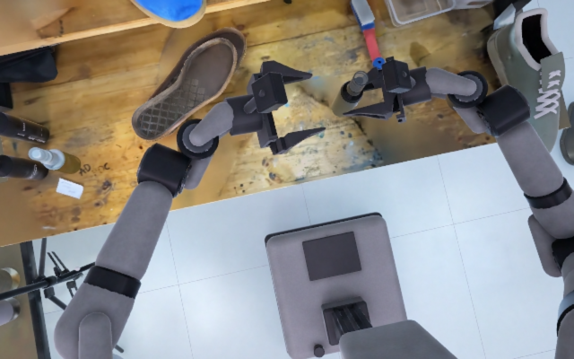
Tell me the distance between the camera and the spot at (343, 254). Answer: 57.2 in
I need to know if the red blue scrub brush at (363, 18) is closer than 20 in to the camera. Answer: no
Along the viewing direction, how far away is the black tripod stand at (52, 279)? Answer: 43.6 in
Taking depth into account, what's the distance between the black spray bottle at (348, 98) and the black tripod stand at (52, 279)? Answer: 39.5 in
